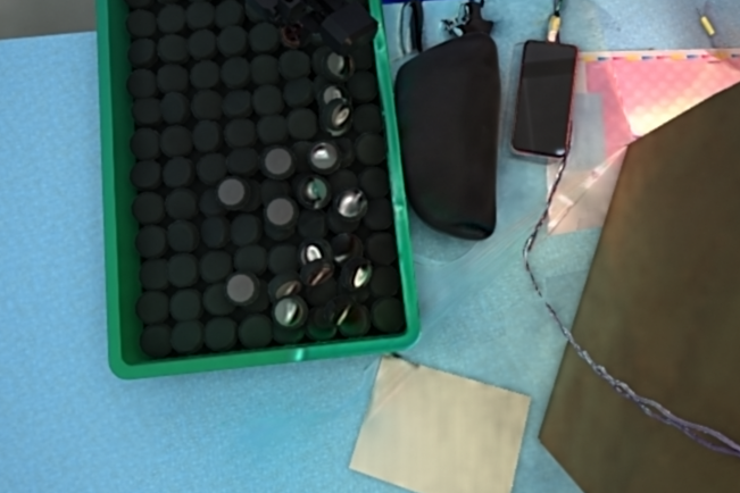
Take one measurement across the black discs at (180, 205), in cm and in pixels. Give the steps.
True size: about 17.2 cm
Edges: (132, 211), (261, 195)
Size in pixels = sqrt((261 - 132)^2 + (211 - 195)^2) = 130 px
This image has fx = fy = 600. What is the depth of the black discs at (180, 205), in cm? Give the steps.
Distance = focal length * true size / size in pixels = 600 * 17.2 / 130 = 79.4 cm
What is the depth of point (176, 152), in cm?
80.6
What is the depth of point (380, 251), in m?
0.77
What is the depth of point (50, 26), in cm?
160.8
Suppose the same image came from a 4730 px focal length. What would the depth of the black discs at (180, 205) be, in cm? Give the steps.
Distance = focal length * true size / size in pixels = 4730 * 17.2 / 130 = 625.8 cm
